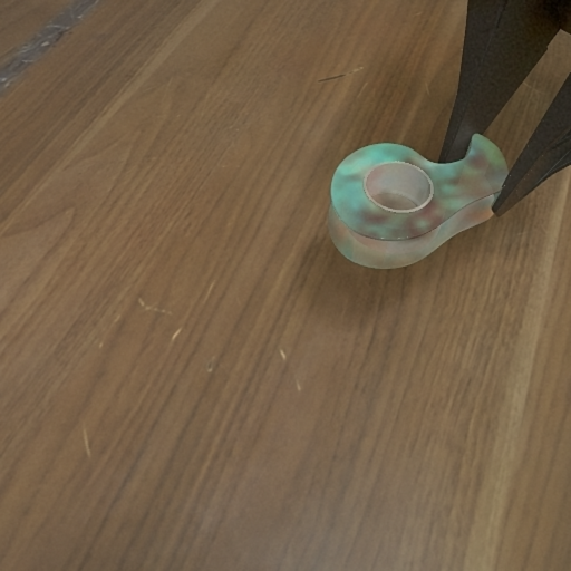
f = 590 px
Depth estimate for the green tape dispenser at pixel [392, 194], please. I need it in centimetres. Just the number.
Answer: 26.4
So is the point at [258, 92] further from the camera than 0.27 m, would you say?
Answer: Yes
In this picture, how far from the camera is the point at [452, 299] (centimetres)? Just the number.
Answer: 31.4
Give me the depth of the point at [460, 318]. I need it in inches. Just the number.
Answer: 12.1
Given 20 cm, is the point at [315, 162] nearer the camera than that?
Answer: No
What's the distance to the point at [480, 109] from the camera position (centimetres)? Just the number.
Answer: 24.9
